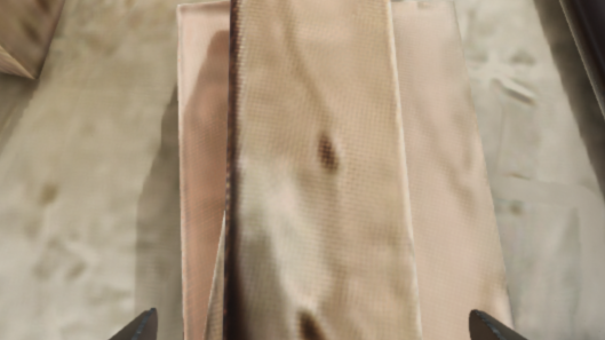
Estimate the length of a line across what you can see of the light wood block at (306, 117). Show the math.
True span ~ 4.6 cm
Opposite edges: (227, 117), (401, 117)
Span in the image = 401 - 227 = 174 px
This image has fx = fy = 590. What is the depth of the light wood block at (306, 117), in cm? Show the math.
Distance = focal length * true span / span in the image = 590 * 4.6 / 174 = 15.6 cm
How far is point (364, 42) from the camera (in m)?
0.162
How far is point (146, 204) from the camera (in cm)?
23.8
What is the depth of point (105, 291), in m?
0.225
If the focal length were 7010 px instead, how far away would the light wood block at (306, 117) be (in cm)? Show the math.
Distance = focal length * true span / span in the image = 7010 * 4.6 / 174 = 185.3 cm
